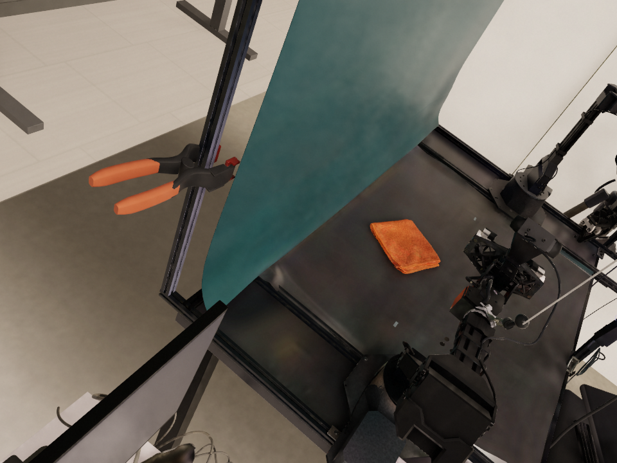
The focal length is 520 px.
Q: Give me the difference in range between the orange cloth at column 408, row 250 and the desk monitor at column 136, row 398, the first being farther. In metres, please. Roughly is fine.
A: about 0.77 metres
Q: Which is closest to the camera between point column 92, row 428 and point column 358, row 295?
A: point column 92, row 428
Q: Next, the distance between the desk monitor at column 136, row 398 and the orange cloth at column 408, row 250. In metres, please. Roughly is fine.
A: about 0.89 metres
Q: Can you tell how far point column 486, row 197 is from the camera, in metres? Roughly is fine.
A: about 1.65 metres
